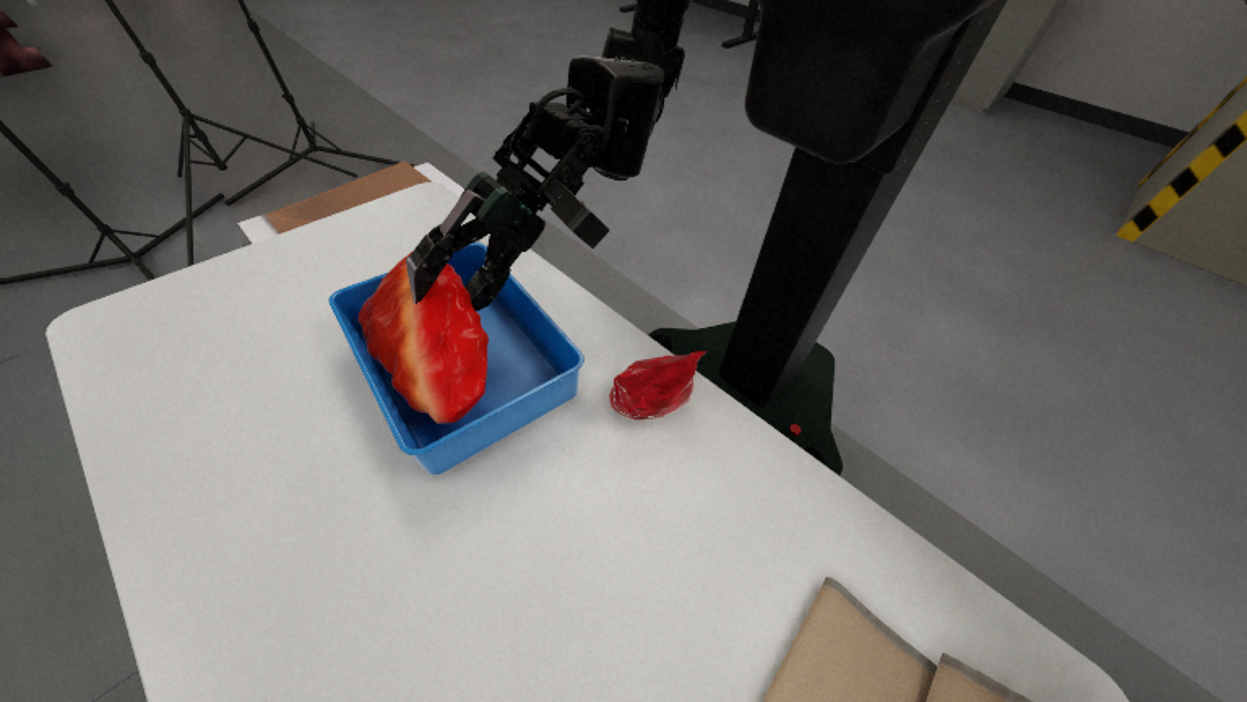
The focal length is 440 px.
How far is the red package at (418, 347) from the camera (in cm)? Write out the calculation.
Actual size ~ 12.5 cm
Edge pixels: (387, 370), (473, 308)
Size in the image = sqrt((473 - 387)**2 + (370 - 308)**2) = 106 px
Distance = focal length * actual size / size in the image = 440 * 12.5 / 106 = 51.9 cm
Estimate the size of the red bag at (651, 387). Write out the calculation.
Actual size ~ 10.7 cm
Edge pixels: (609, 394), (693, 382)
Size in the image = sqrt((693 - 609)**2 + (394 - 382)**2) = 85 px
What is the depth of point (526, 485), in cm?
49.4
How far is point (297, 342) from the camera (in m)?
0.612
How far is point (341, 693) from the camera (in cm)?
37.0
